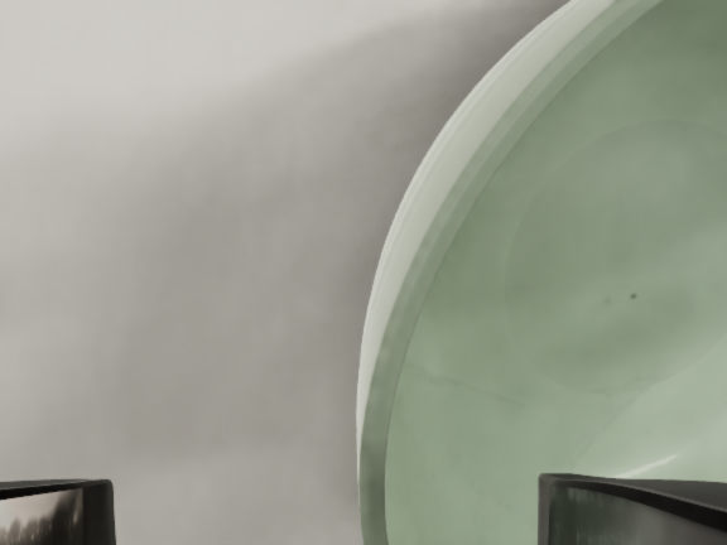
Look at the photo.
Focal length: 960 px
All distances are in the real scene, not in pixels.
The segment joining pixel (563, 304) and pixel (42, 201) has a length of 4 inches.
The estimated depth of pixel (572, 189) from the camera is 6 inches.
Behind pixel (410, 231), at a greater camera distance, sits pixel (293, 294), by 2 inches.
From the lens, pixel (563, 304) is about 7 inches away.
The camera depth at pixel (680, 170) is 7 inches.
The distance from the camera to pixel (42, 201) is 6 inches.
The distance between the lens and pixel (617, 256) is 7 inches.
